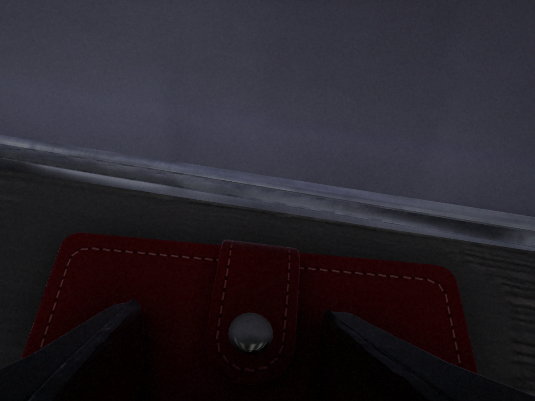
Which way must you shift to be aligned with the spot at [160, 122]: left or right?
left
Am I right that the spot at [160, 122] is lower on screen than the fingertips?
no
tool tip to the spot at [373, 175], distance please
11.5 centimeters
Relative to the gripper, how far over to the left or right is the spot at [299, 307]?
right by 1.7 centimeters
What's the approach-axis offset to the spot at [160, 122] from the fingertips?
10.4 centimeters
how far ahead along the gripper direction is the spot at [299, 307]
0.9 centimeters
